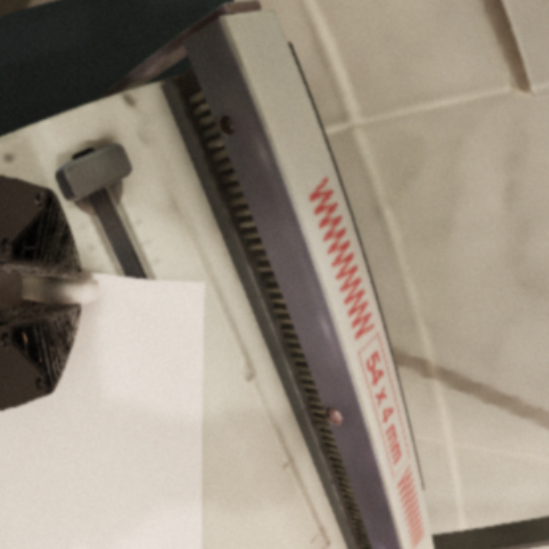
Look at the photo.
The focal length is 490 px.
**Distance, the surface at (124, 416) to the surface at (414, 295), in metres?**
0.290 meters

**which is nearer, the surface at (439, 401) or the surface at (104, 217)**
the surface at (104, 217)

**What is the Euclidean distance between the surface at (468, 516) and the surface at (376, 540), in metres?**
0.329 meters

**Is the surface at (376, 540) nearer to the point the photo was taken from than the surface at (124, 416)?**
no

**Camera-wise, the surface at (366, 276) or the surface at (414, 295), which is closer?**
the surface at (366, 276)

**Estimate the camera's range to the surface at (468, 516). Measure in metres.**
0.506 meters

